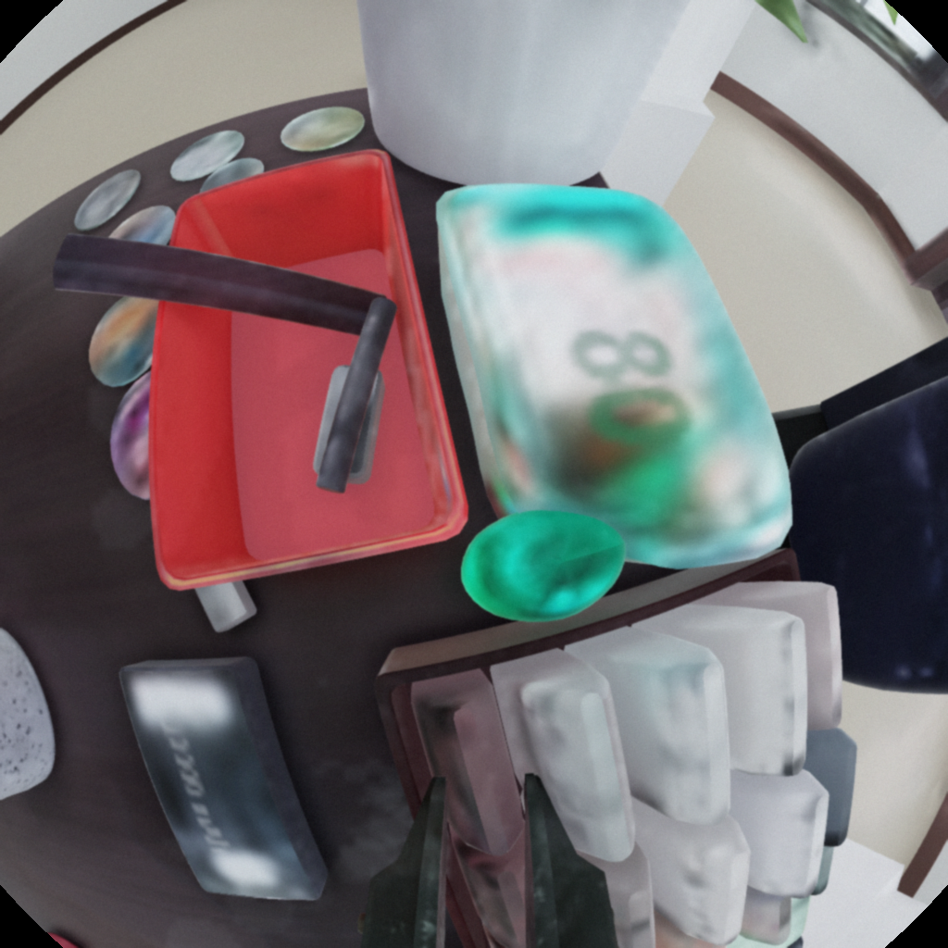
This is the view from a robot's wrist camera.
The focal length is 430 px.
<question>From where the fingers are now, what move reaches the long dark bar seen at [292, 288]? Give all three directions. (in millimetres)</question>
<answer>66 to the left; 129 up; 73 forward</answer>
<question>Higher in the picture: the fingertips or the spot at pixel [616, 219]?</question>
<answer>the spot at pixel [616, 219]</answer>
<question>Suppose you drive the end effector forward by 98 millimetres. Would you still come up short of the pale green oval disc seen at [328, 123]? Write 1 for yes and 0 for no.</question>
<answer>1</answer>
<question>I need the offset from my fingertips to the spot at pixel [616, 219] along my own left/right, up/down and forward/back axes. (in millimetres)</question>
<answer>47 to the right; 154 up; 76 forward</answer>
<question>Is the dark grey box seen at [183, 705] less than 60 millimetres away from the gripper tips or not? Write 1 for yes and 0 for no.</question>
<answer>0</answer>
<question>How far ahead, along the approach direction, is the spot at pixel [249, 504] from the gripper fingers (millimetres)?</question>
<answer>70</answer>
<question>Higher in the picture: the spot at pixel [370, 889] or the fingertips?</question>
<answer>the fingertips</answer>
